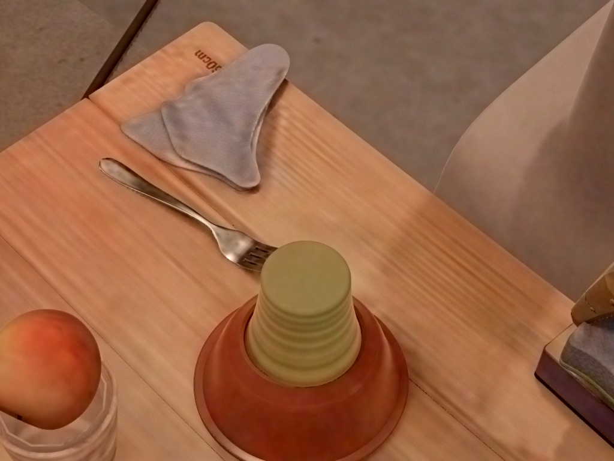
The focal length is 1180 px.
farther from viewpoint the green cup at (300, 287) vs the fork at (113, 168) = the fork
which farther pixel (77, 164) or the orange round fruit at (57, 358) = pixel (77, 164)
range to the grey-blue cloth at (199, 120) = 104 centimeters
